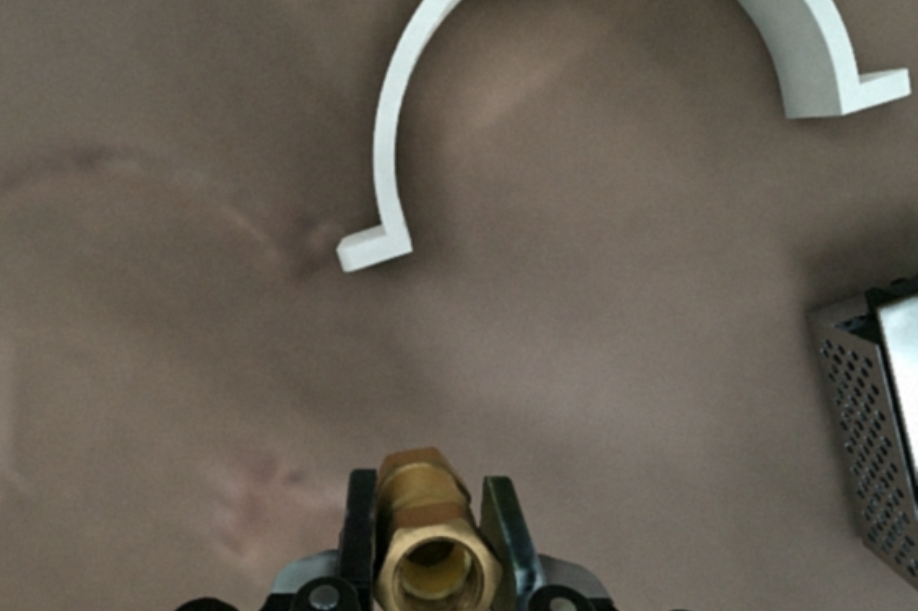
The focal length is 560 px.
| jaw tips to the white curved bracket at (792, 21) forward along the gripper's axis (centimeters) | 6.7 |
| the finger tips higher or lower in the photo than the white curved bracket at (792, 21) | lower |
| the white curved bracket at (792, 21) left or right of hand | right |
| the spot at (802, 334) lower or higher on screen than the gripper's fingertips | higher |
